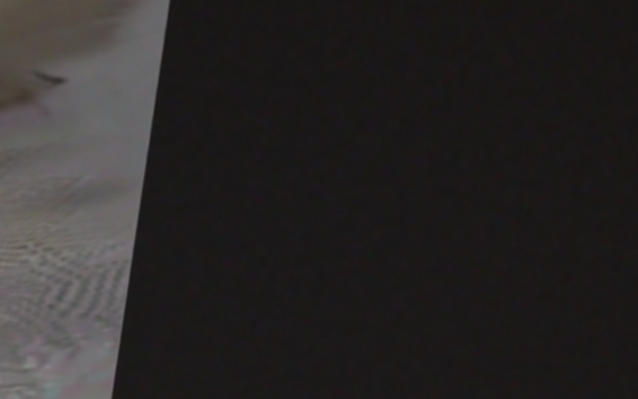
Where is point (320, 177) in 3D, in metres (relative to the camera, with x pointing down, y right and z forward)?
(-0.003, 0.000, 0.601)

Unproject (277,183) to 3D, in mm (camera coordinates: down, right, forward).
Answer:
(-2, -6, 600)

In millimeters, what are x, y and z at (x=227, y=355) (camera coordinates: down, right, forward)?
(23, -13, 583)

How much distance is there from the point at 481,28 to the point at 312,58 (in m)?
0.027

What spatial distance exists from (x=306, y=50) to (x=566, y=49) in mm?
40

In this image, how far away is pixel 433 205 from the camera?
0.598 meters

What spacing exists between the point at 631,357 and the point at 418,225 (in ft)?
0.126

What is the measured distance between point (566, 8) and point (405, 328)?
0.064 metres

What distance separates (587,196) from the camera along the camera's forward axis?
59.9 cm

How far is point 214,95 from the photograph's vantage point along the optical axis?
1.997 feet

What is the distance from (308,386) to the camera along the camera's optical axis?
58.1 cm

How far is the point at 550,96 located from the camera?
609 millimetres

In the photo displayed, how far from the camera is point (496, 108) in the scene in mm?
608

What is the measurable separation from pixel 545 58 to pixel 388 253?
0.142ft

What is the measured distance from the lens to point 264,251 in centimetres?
59.3

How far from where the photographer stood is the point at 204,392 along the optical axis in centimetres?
58.0

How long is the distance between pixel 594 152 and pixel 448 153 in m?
0.022

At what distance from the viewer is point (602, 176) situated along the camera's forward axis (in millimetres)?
601
